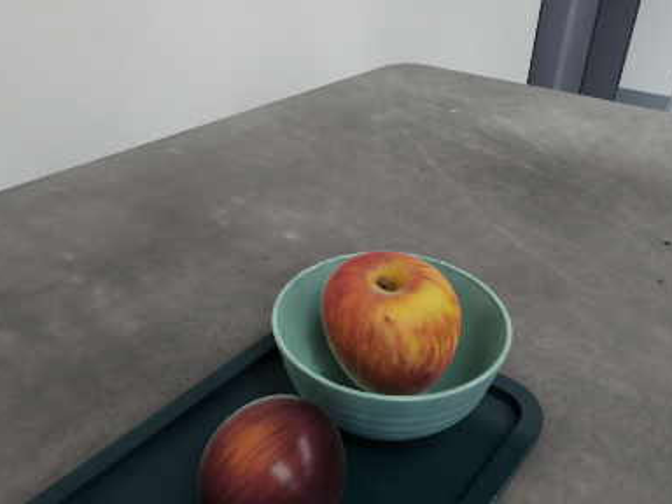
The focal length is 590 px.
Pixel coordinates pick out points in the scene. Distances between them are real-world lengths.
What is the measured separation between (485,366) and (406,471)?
0.221 feet

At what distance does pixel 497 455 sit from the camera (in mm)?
292

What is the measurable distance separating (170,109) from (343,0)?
1.088 ft

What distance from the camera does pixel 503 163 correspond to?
0.63m

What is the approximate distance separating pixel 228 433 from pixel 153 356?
141 millimetres

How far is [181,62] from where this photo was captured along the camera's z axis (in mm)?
678

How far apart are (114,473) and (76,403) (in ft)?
0.21

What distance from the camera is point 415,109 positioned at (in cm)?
78.7

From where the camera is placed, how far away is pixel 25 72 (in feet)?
1.80

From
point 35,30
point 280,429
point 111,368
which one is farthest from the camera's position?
point 35,30

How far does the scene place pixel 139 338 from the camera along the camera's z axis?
380 millimetres

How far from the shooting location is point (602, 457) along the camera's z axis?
30.4 cm

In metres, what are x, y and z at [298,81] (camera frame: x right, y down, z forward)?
(-0.054, -0.244, 0.841)

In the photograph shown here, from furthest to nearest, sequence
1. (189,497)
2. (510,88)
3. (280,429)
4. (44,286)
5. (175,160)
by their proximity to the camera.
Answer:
(510,88)
(175,160)
(44,286)
(189,497)
(280,429)

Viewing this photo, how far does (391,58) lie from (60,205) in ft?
2.10

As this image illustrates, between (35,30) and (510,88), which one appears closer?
(35,30)

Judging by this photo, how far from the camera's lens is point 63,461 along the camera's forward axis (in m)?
0.30

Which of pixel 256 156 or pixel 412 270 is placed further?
pixel 256 156

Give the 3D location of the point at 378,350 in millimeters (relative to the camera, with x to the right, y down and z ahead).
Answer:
(20, 47, 278)

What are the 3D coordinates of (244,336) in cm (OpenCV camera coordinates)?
(-6.0, 5.5, 38.3)

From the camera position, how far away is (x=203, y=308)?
408 mm

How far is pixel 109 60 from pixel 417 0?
1.920 feet

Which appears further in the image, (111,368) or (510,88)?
(510,88)
